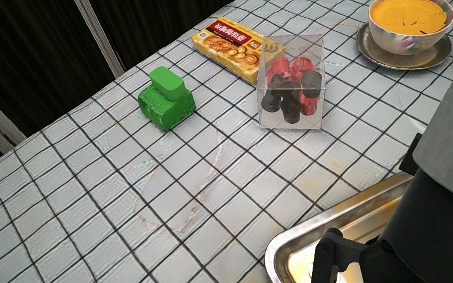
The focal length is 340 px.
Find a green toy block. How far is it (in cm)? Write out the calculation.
Position in the image: (167, 109)
Edge pixels: (151, 81), (180, 120)
Size in the image = √((180 − 151)² + (120 − 81)²) = 49 px
True size ≈ 7.2 cm
Distance from the camera = focal length × true size ÷ size in the image = 340 × 7.2 ÷ 49 = 50.0 cm
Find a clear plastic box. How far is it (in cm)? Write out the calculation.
Position in the image: (286, 66)
Edge pixels: (290, 35), (290, 129)
Size in the image = 129 − 35 = 94 px
True size ≈ 13.2 cm
Distance from the camera = focal length × true size ÷ size in the image = 340 × 13.2 ÷ 94 = 47.7 cm
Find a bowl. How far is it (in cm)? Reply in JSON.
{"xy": [420, 43], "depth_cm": 48.2}
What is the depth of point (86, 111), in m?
0.555
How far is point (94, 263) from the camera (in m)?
0.394
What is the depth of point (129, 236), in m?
0.409
